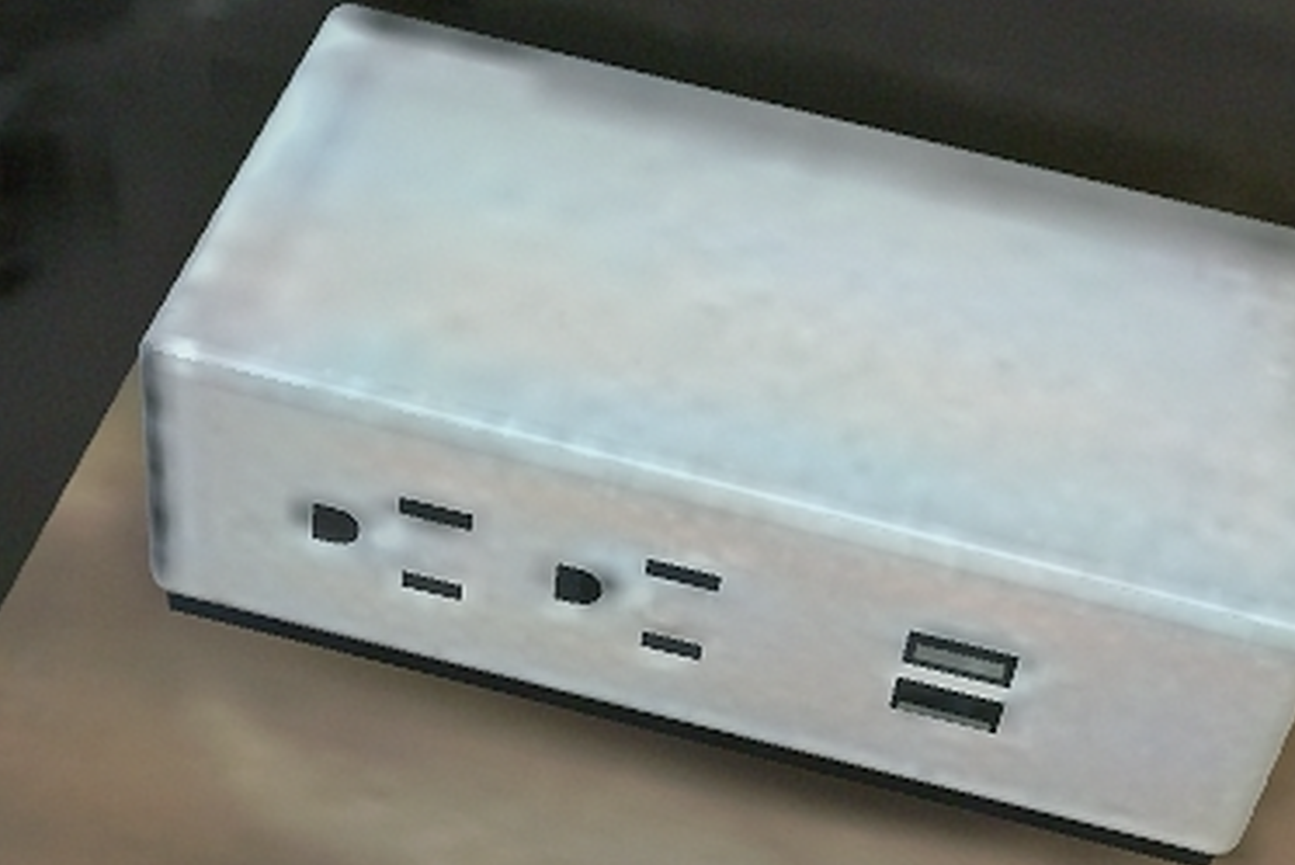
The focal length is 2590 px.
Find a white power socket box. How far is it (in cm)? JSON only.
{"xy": [650, 512], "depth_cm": 29.6}
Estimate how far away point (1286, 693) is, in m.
0.295
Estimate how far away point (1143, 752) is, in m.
0.307
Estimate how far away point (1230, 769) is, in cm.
30.5
